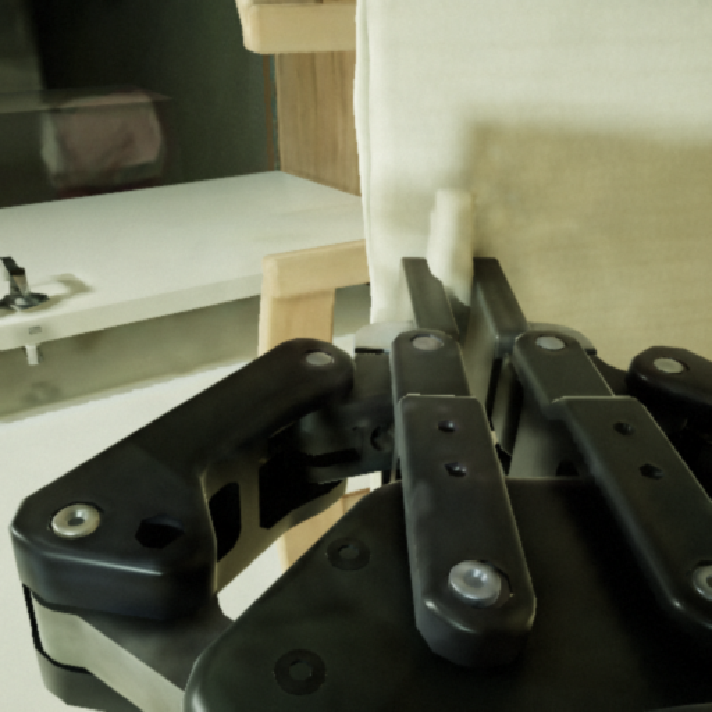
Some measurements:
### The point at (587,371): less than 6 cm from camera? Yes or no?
No

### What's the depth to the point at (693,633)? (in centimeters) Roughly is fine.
8

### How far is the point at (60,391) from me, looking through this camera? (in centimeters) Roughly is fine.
151

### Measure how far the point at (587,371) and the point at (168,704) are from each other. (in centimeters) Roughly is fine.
8

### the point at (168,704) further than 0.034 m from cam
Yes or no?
Yes

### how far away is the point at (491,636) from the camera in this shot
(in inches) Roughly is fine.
3

